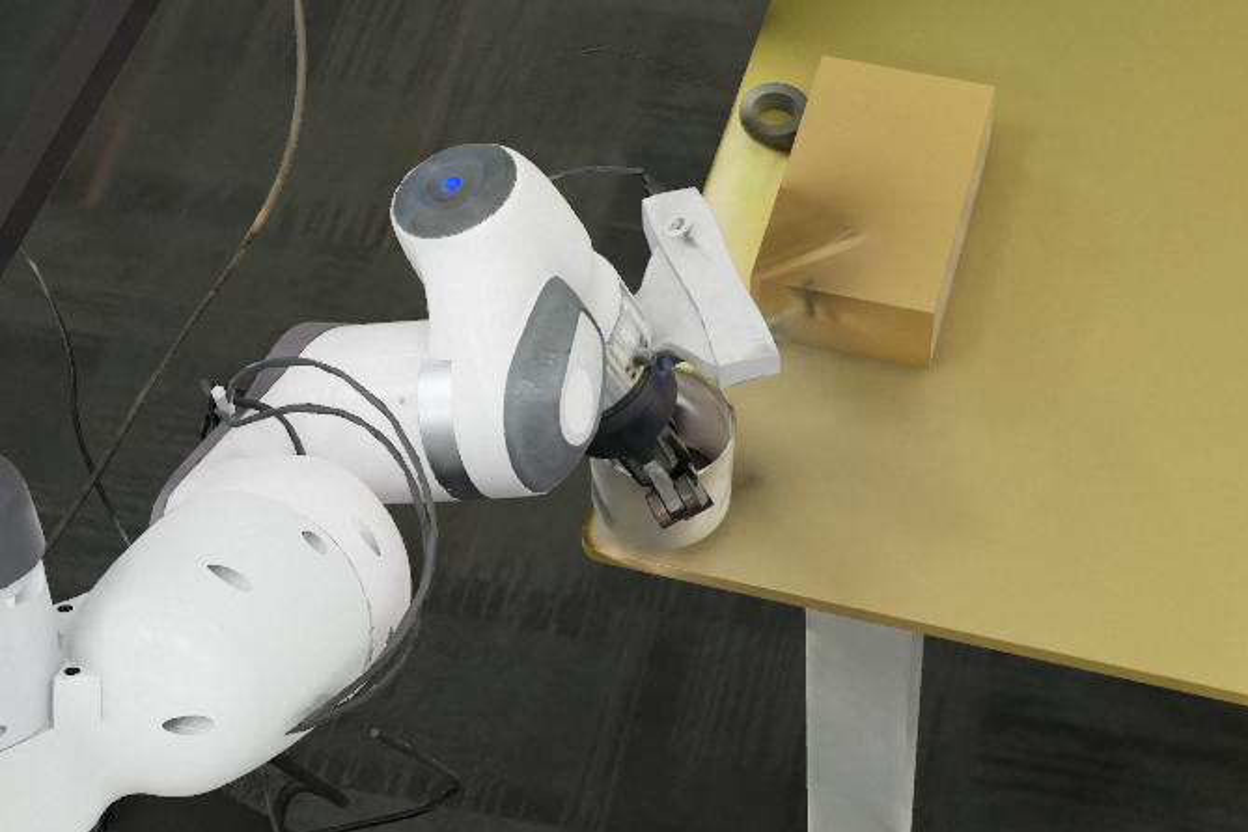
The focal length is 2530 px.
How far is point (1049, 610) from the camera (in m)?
1.607
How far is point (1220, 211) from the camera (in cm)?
179.0
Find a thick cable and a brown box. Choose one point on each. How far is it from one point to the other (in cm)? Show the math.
Thick cable: at (301, 55), depth: about 137.5 cm
Brown box: at (872, 153), depth: about 174.0 cm
Offset across the image: about 33.3 cm
Depth offset = 174.0 - 137.5 = 36.5 cm
Total distance = sqrt(offset across the image^2 + depth offset^2) = sqrt(33.3^2 + 36.5^2) = 49.4 cm
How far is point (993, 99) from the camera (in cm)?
177.4
